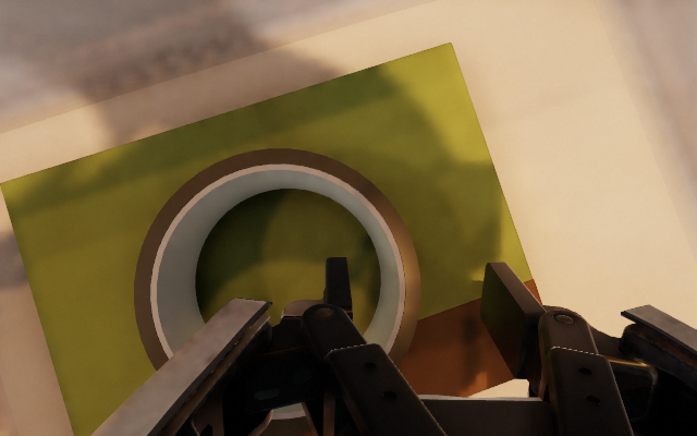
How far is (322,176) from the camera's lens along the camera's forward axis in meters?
0.16

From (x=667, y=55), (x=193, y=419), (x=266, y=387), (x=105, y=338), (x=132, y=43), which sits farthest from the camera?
(x=667, y=55)

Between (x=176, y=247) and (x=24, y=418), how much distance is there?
0.450 ft

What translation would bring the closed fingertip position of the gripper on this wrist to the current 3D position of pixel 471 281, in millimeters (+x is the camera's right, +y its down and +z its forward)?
(28, 5, 32)

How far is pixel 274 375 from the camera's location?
117mm

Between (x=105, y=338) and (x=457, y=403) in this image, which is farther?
(x=105, y=338)

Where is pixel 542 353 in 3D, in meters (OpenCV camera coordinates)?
(0.045, 0.032, 0.113)

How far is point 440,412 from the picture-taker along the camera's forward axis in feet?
0.31

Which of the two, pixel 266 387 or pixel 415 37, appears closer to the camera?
pixel 266 387

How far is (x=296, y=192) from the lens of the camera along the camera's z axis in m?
0.20

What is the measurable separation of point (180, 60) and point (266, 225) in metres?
0.10

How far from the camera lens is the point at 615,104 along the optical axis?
9.92 inches

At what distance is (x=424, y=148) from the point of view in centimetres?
20.7

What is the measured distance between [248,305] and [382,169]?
0.10m

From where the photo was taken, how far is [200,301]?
7.76 inches

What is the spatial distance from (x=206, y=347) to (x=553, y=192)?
204mm

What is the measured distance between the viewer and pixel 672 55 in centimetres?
23.1

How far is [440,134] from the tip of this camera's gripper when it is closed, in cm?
7.0

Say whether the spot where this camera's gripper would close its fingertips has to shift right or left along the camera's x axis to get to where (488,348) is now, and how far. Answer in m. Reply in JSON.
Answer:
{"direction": "right", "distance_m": 0.035}

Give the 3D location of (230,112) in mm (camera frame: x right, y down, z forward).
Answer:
(-49, -44, 203)

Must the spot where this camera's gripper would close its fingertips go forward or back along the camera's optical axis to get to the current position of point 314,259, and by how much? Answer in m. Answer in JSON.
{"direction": "forward", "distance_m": 0.028}

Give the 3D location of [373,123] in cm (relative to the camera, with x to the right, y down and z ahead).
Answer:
(1.0, -4.0, 20.6)

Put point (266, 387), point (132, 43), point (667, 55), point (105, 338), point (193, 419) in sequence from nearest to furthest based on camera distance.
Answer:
1. point (193, 419)
2. point (266, 387)
3. point (105, 338)
4. point (132, 43)
5. point (667, 55)

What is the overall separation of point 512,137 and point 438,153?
0.210 feet

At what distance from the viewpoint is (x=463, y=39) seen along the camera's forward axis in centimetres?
25.0

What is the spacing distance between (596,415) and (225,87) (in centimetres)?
21.2

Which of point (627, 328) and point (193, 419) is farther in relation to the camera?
point (627, 328)
